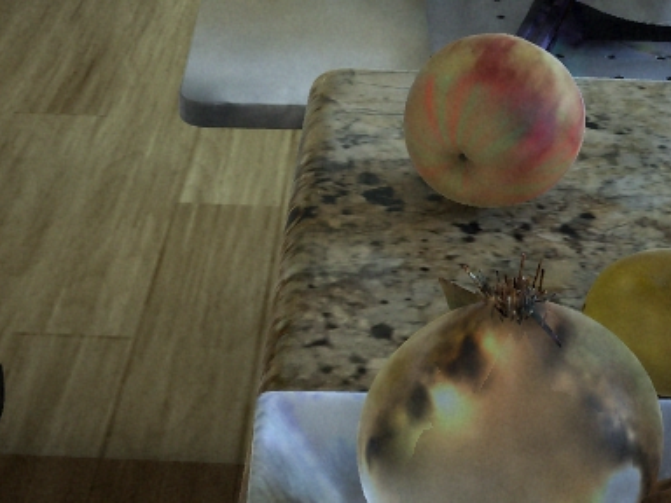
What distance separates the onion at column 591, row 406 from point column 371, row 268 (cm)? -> About 24.0 cm.
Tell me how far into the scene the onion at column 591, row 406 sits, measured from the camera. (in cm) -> About 39.1 cm.
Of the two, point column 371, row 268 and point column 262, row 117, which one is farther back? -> Point column 262, row 117.
